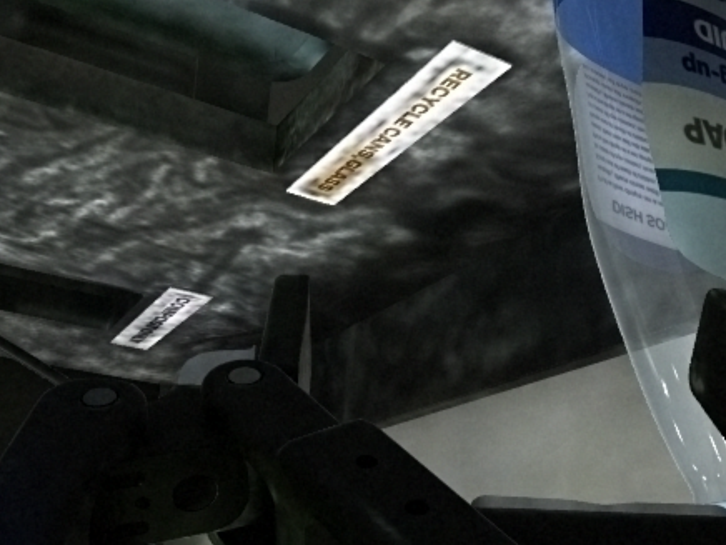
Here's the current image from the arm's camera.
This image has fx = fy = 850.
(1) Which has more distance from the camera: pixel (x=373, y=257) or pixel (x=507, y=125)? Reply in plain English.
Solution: Measured from the camera, the farther of pixel (x=507, y=125) and pixel (x=373, y=257) is pixel (x=373, y=257).
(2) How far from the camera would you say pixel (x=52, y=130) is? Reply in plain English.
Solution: Seen from the camera, pixel (x=52, y=130) lies at a depth of 49.4 centimetres.
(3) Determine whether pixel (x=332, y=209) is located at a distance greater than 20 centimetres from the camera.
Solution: Yes.
